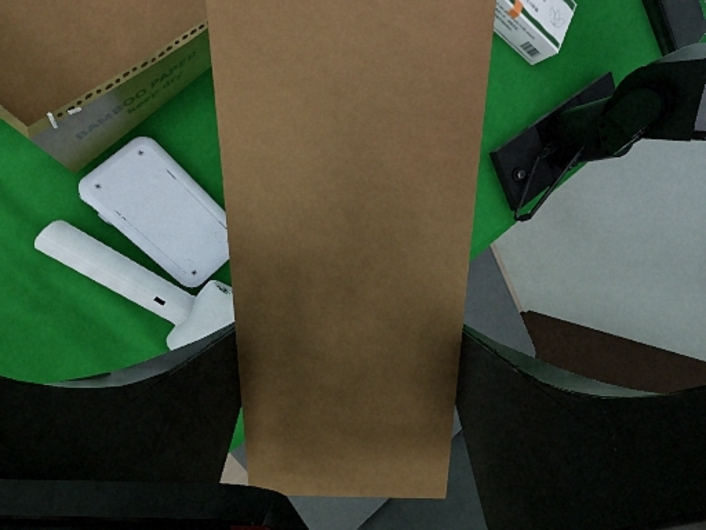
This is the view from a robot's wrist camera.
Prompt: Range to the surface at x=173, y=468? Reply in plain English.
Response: The distance from the camera to the surface at x=173, y=468 is 8.5 cm.

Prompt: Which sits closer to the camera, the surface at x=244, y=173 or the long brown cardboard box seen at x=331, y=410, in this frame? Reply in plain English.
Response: Of the two, the surface at x=244, y=173 and the long brown cardboard box seen at x=331, y=410, the one nearest the camera is the surface at x=244, y=173.

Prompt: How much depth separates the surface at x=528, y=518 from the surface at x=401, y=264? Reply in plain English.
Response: The difference in camera distance, the surface at x=401, y=264 minus the surface at x=528, y=518, is 3.2 cm.

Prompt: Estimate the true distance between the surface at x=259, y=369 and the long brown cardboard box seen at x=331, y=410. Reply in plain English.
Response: In the real scene, the surface at x=259, y=369 and the long brown cardboard box seen at x=331, y=410 are separated by 3.1 cm, point to point.

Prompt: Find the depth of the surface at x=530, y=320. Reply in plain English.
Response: In camera coordinates, the surface at x=530, y=320 has a depth of 131.9 cm.

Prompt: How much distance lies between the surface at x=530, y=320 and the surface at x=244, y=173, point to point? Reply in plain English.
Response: The 3D distance between the surface at x=530, y=320 and the surface at x=244, y=173 comes to 143.0 cm.

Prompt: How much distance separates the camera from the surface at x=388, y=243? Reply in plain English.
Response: Measured from the camera, the surface at x=388, y=243 is 11.2 cm away.

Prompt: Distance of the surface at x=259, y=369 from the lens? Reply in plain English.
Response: The camera is separated from the surface at x=259, y=369 by 12.5 cm.

